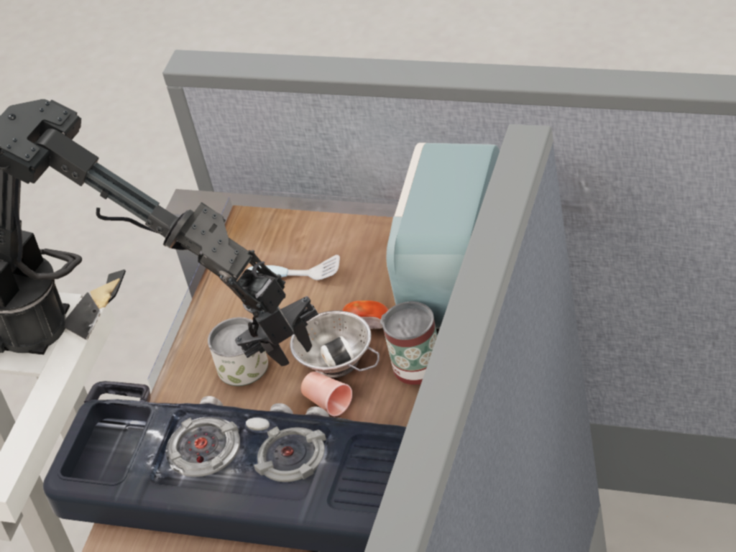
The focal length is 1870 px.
**Please tell me the depth of the dark blue toy stove at pixel (305, 494) as seen from the camera.
(A) 1.18 metres (B) 3.70 metres (C) 2.09 metres**
C

**Please report the distance between the lens and point (18, 115).
(A) 3.11 metres (B) 1.44 metres (C) 2.12 metres**
C

**The pink cup at pixel (320, 387) is how far from the camera?
(A) 3.16 metres (B) 4.52 metres (C) 1.54 metres (D) 2.21 metres**
D

**Calculate the distance from the pink cup at pixel (320, 387) to the dark blue toy stove at pixel (305, 494).
(A) 0.17 metres (B) 0.11 metres (C) 0.08 metres**
A

**Find the depth of point (201, 517).
(A) 2.09 metres (B) 1.22 metres (C) 3.58 metres (D) 0.71 metres**
A

